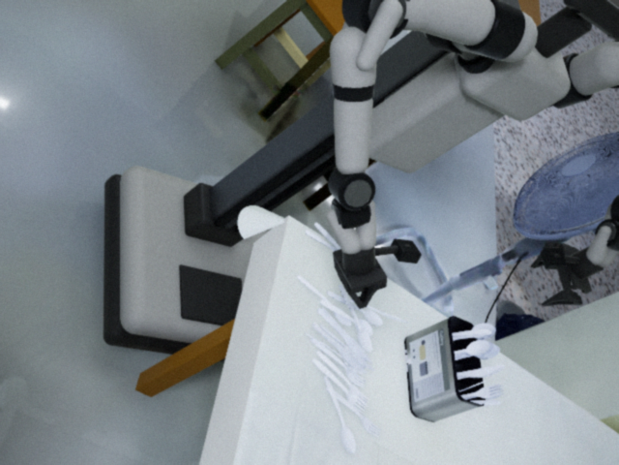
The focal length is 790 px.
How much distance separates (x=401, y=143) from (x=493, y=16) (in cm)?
42.7

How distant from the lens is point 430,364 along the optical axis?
63.63 inches

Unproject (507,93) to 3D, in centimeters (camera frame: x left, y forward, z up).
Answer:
(-36.3, 145.3, 25.5)

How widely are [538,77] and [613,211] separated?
1.184 feet

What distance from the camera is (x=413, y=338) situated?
1681mm

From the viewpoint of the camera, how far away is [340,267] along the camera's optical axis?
1.373 meters

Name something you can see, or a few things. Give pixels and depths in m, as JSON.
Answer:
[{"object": "white plastic fork", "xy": [354, 397], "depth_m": 1.521}, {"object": "pedestal fan", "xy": [582, 193], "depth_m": 2.404}, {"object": "stool", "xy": [315, 10], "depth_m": 2.575}]

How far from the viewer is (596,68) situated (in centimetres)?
146.4

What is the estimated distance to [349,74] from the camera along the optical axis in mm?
1178

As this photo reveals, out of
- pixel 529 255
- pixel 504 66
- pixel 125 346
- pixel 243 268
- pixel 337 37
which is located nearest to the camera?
pixel 337 37

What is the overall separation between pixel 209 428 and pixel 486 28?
0.837 meters

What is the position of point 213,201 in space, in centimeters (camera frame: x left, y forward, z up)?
(25.7, 210.9, 8.4)

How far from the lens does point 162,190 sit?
7.026 feet

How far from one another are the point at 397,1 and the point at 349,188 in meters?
0.292

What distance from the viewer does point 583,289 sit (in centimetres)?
165.1

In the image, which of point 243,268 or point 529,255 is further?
point 529,255

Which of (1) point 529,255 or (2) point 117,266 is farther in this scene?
(1) point 529,255

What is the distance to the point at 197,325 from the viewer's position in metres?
2.036
